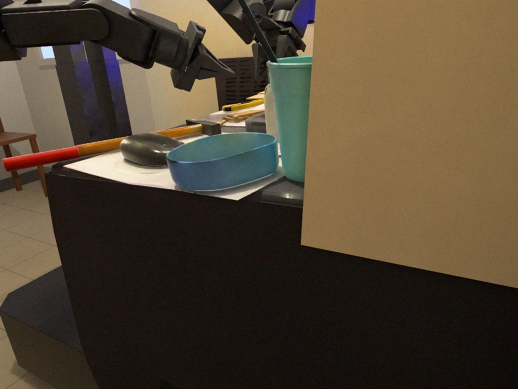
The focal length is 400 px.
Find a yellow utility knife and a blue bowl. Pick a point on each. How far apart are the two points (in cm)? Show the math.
Yellow utility knife: at (233, 106), depth ≈ 77.2 cm
Blue bowl: at (200, 173), depth ≈ 34.1 cm
Difference in the image plane ≈ 15.3 cm
Depth difference = 77.2 − 34.1 = 43.1 cm
Straight-line distance = √(difference in the image plane² + depth difference²) = √(15.3² + 43.1²) = 45.7 cm
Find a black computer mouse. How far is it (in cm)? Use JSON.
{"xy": [142, 154], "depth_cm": 43.7}
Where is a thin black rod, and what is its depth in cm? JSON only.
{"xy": [258, 30], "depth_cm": 31.8}
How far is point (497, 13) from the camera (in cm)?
21.4
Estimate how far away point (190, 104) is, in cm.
234.3
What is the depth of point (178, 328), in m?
0.476
